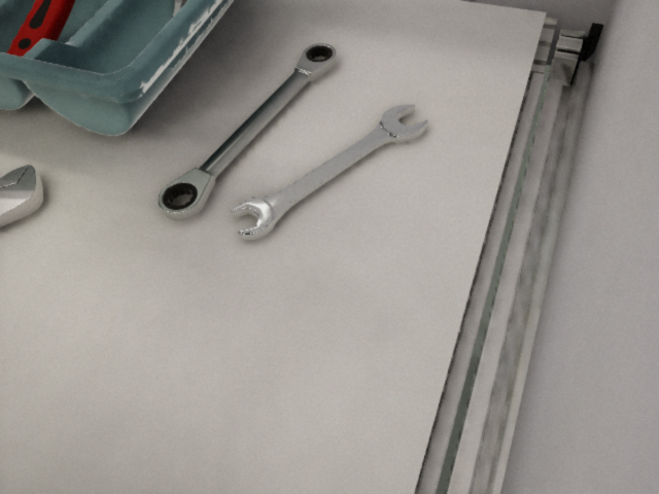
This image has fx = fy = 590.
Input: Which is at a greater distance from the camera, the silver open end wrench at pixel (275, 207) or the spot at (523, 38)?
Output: The spot at (523, 38).
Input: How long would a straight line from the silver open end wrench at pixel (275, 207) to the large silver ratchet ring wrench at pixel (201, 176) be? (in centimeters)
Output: About 7.0 cm.
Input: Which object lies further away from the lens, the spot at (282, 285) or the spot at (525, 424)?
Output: The spot at (282, 285).
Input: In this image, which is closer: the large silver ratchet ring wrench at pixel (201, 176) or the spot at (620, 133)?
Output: The spot at (620, 133).
